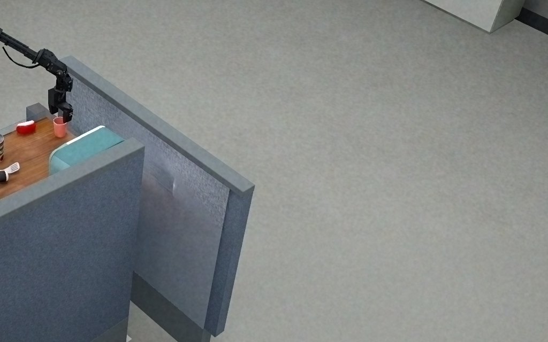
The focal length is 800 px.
Is the pink plastic cup seen at <59, 123> less than 3.2 metres out from the lens? True or false? Answer: True.
If I'm looking through this camera, how far away is the spot at pixel <14, 132>? Answer: Depth: 2.49 metres.
How far back from the lens is the spot at pixel <4, 160>? Answer: It's roughly 2.37 metres from the lens.
Give me the depth of the spot at pixel <47, 137>. Answer: 2.50 metres.
How far into the scene is the spot at pixel <47, 145>, counting from the camera? Answer: That's 2.47 metres.
